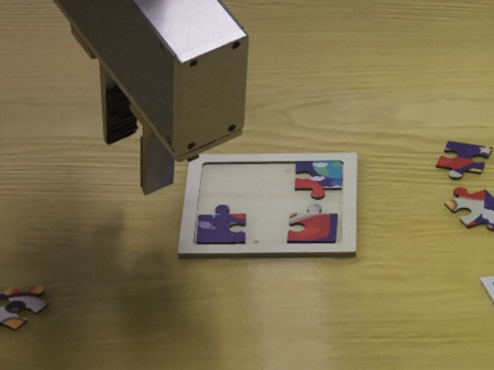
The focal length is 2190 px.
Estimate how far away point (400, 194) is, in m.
1.403
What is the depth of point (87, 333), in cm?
129.3
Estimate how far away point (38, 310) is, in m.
1.309
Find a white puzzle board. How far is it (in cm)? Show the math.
Pixel: (266, 216)
Endpoints: (183, 206), (356, 205)
Apparent size = sqrt((356 - 183)**2 + (206 - 205)**2) = 173 px
Real size ~ 11.0 cm
Distance = focal length * real size / apparent size = 2190 * 11.0 / 173 = 139.2 cm
